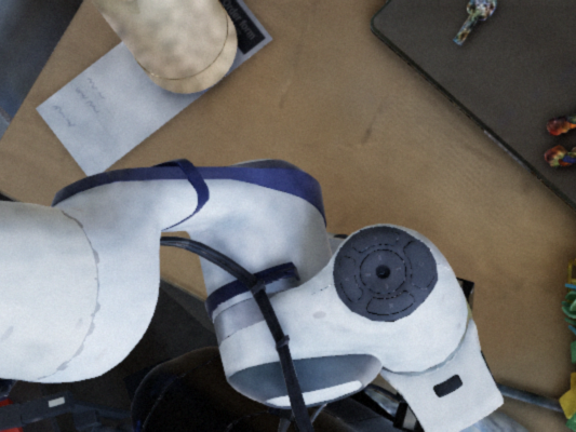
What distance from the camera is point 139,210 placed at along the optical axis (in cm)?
131.0

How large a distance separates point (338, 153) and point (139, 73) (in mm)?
206

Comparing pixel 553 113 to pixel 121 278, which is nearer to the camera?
pixel 121 278

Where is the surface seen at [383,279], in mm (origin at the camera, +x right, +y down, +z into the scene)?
(65, 43, 1378)

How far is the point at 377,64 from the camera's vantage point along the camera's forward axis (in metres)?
1.821

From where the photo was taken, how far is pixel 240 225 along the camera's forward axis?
56.68 inches

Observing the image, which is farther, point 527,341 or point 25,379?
point 527,341

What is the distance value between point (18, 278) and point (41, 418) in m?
0.610

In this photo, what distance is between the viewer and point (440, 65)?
178.9 centimetres

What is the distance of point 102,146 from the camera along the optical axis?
1850 millimetres

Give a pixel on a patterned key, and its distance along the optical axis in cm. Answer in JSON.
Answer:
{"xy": [474, 12], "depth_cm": 179.2}

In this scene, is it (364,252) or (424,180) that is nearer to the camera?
(364,252)

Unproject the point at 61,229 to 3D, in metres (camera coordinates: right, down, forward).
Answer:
(-0.138, 0.008, 1.222)

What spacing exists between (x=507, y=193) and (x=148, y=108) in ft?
1.121

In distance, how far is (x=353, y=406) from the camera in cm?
183.5

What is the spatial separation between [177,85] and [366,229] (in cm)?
47.2

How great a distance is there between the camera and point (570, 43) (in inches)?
69.71

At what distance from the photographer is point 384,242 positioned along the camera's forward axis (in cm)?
138.6
